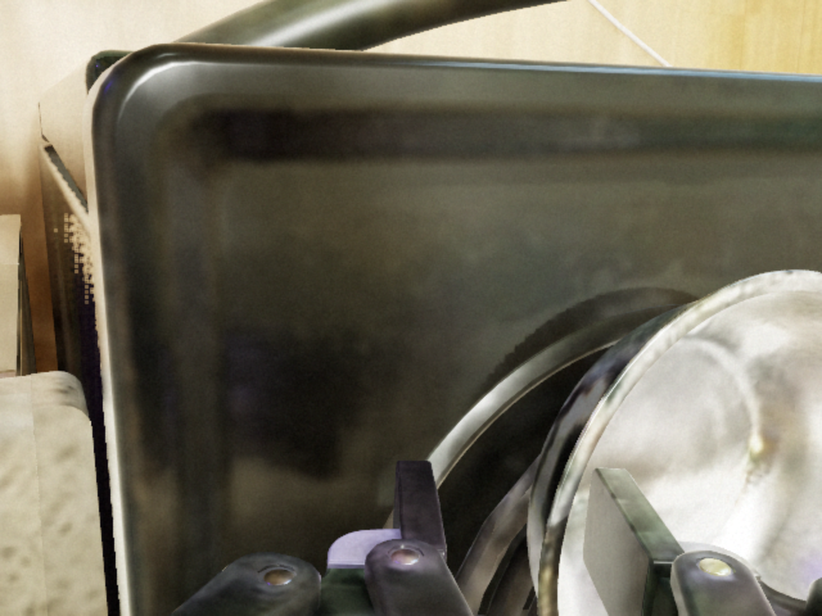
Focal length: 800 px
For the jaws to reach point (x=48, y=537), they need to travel 11 cm to the left, 3 cm down and 4 cm forward.
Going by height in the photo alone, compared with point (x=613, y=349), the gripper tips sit lower.
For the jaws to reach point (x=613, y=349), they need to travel 2 cm to the right, 3 cm up and 1 cm forward.
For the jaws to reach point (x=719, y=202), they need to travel 7 cm to the right, 6 cm up and 6 cm forward.
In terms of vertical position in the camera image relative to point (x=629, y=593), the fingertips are further up.
